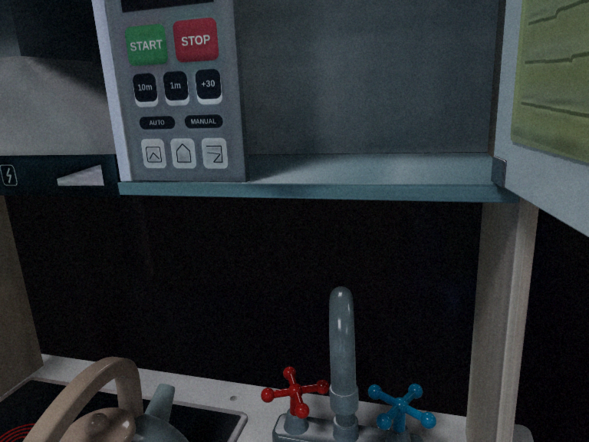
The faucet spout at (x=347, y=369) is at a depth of 28.1cm.
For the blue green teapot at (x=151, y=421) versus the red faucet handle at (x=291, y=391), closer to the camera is the blue green teapot.
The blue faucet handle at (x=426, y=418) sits 32.8cm from the camera.
